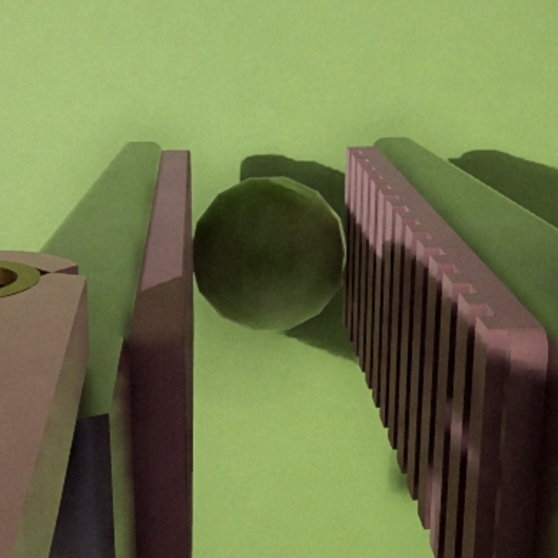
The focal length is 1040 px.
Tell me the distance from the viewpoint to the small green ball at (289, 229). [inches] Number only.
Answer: 4.2
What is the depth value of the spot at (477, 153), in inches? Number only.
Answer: 5.2
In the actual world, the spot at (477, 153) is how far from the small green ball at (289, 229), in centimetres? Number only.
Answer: 3.6
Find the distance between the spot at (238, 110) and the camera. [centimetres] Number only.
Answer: 12.8
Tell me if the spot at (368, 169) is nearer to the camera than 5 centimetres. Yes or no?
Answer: no
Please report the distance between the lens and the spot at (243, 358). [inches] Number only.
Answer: 5.2
